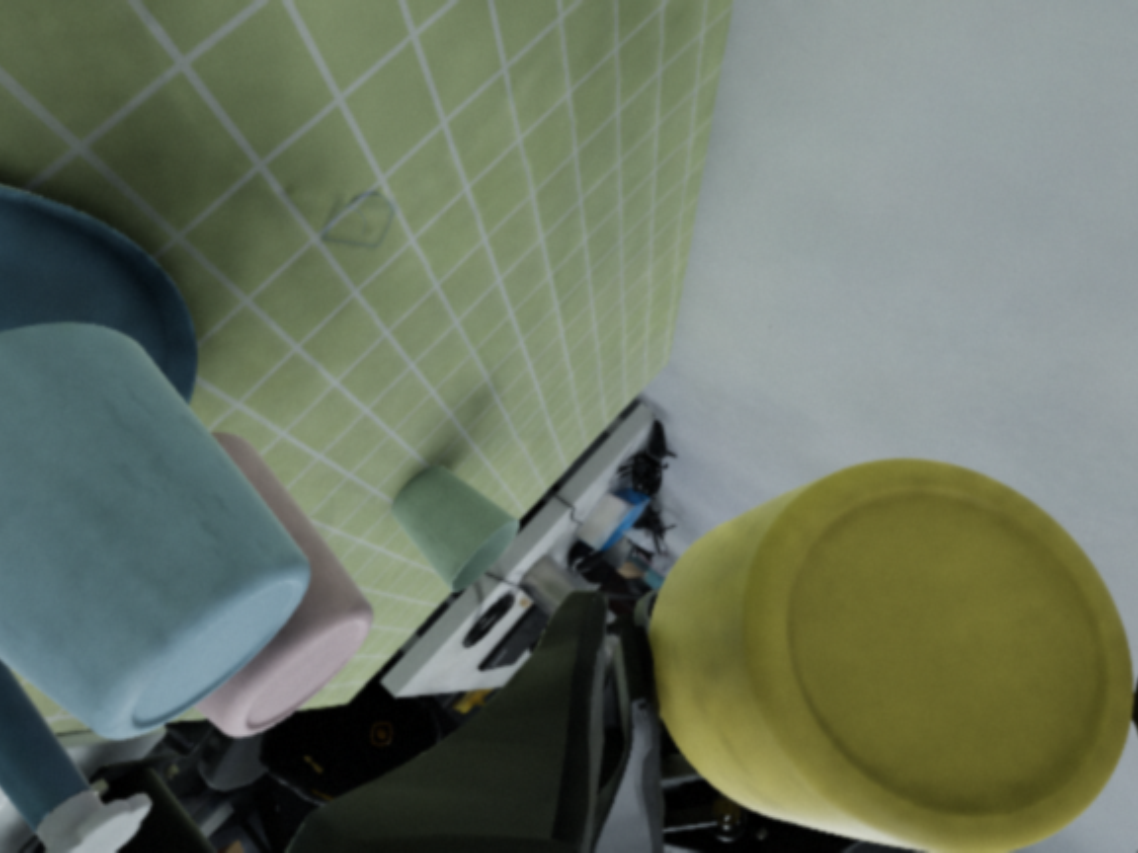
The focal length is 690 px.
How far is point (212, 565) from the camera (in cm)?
15.5
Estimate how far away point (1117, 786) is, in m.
0.994
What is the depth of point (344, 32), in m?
0.249
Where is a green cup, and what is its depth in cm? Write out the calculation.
Location: (451, 549)
Endpoints: (421, 552), (480, 493)
Span in pixels = sqrt((480 - 421)**2 + (552 - 493)**2) = 83 px
Actual span ~ 6.4 cm
Depth = focal length * actual span / span in pixels = 690 * 6.4 / 83 = 53.2 cm
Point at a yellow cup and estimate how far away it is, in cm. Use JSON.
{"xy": [937, 694], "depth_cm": 10.0}
